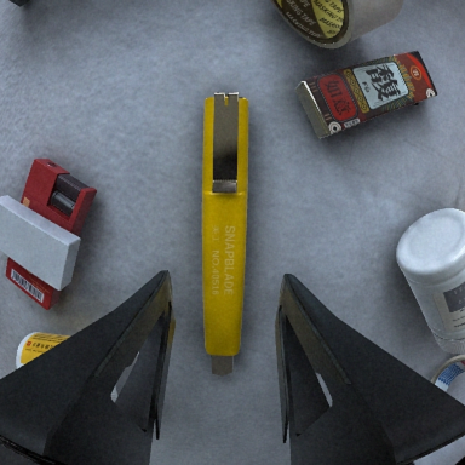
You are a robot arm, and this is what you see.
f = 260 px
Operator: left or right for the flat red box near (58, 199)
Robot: Horizontally, the flat red box near (58, 199) is offset from the gripper to the left.
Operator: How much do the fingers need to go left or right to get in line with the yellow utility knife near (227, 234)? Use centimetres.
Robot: Seen from the wrist camera, the yellow utility knife near (227, 234) is offset from the fingertips by 0.1 cm to the right.
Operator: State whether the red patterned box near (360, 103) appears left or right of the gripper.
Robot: To bring the tool in line with the red patterned box near (360, 103), nudge it right.
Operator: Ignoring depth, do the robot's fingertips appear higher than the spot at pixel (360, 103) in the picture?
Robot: No.
